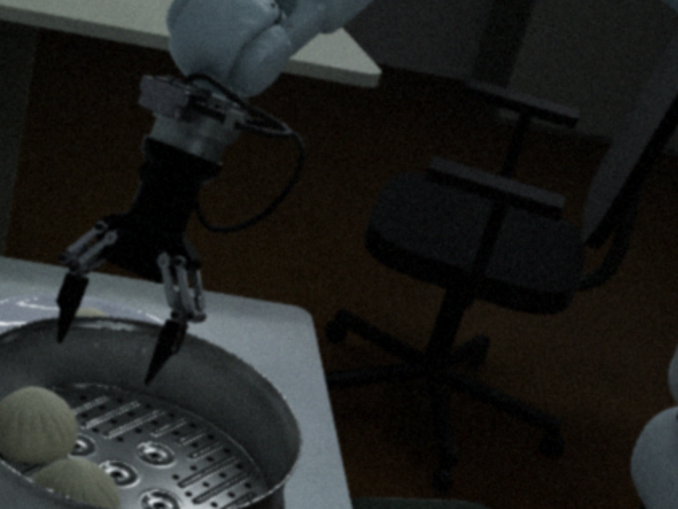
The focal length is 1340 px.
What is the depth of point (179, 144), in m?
1.08
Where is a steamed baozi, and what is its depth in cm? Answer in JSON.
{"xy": [42, 419], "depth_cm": 114.8}
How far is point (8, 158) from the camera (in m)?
2.77
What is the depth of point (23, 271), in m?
1.76
